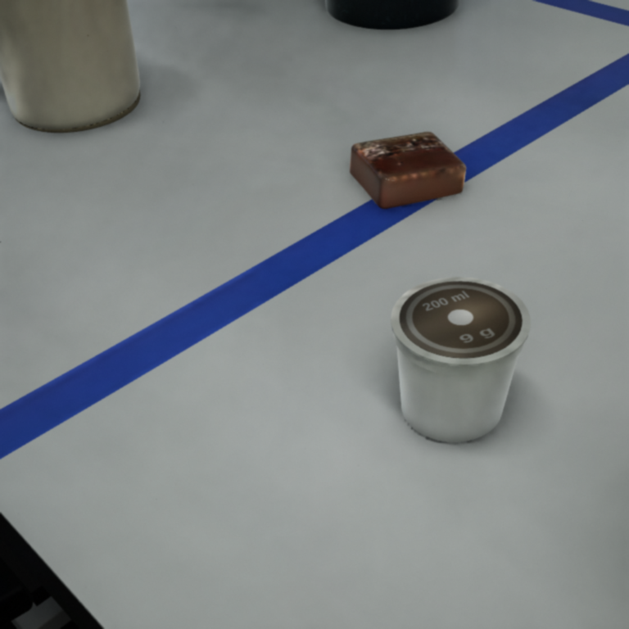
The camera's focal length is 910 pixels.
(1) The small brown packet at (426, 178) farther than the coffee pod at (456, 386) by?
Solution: 0.142 m
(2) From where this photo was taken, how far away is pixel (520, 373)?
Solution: 0.348 m
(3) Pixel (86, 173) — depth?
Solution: 0.487 m
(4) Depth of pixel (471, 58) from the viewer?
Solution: 0.576 m
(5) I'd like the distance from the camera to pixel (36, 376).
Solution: 0.361 m
